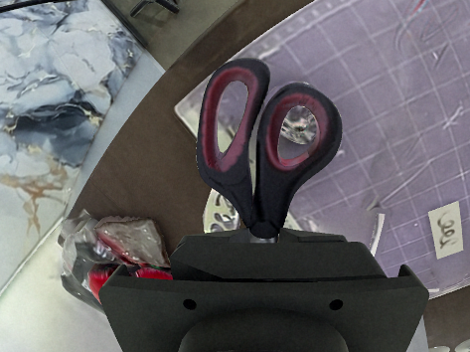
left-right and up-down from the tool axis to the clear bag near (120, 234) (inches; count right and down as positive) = [-7, 2]
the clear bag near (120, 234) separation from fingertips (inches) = 8
